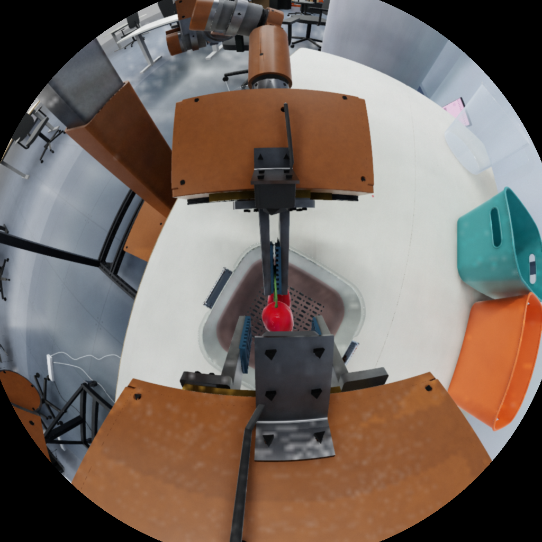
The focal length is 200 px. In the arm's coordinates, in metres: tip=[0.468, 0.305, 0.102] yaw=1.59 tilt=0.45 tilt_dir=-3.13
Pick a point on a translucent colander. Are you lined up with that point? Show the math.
Translucent colander: at (222, 290)
Spot straight below the gripper: (279, 324)
Gap right in the image ≈ -0.058 m
Gap up in the image ≈ 0.032 m
Image right, in the arm's axes = (cos(yaw), sin(yaw)) = (cos(1.59), sin(1.59)) = (-0.019, 1.000)
Image up, in the arm's axes = (-sin(yaw), cos(yaw)) = (-1.000, -0.019)
Move = gap right × image right + gap up × image up = -0.058 × (-0.019, 1.000) + 0.032 × (-1.000, -0.019) = (-0.031, -0.059) m
Goal = tip + move = (0.468, 0.305) + (-0.031, -0.059) = (0.437, 0.246) m
Length of the move = √((-0.031)² + (-0.059)²) = 0.067 m
Lined up (within 0.02 m)? 0.067 ≥ 0.02, so no
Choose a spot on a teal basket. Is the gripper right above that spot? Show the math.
Teal basket: at (498, 259)
Spot straight below the gripper: (279, 324)
Gap right in the image ≈ 0.354 m
Gap up in the image ≈ 0.065 m
Image right, in the arm's axes = (cos(yaw), sin(yaw)) = (cos(1.59), sin(1.59)) = (-0.019, 1.000)
Image up, in the arm's axes = (-sin(yaw), cos(yaw)) = (-1.000, -0.019)
Move = gap right × image right + gap up × image up = 0.354 × (-0.019, 1.000) + 0.065 × (-1.000, -0.019) = (-0.072, 0.353) m
Goal = tip + move = (0.468, 0.305) + (-0.072, 0.353) = (0.396, 0.658) m
Length of the move = √((-0.072)² + 0.353²) = 0.360 m
Lined up (within 0.02 m)? 0.360 ≥ 0.02, so no
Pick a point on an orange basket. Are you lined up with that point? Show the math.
Orange basket: at (482, 328)
Spot straight below the gripper: (279, 324)
Gap right in the image ≈ 0.390 m
Gap up in the image ≈ -0.055 m
Image right, in the arm's axes = (cos(yaw), sin(yaw)) = (cos(1.59), sin(1.59)) = (-0.019, 1.000)
Image up, in the arm's axes = (-sin(yaw), cos(yaw)) = (-1.000, -0.019)
Move = gap right × image right + gap up × image up = 0.390 × (-0.019, 1.000) + (-0.055) × (-1.000, -0.019) = (0.048, 0.391) m
Goal = tip + move = (0.468, 0.305) + (0.048, 0.391) = (0.516, 0.696) m
Length of the move = √(0.048² + 0.391²) = 0.394 m
Lined up (within 0.02 m)? 0.394 ≥ 0.02, so no
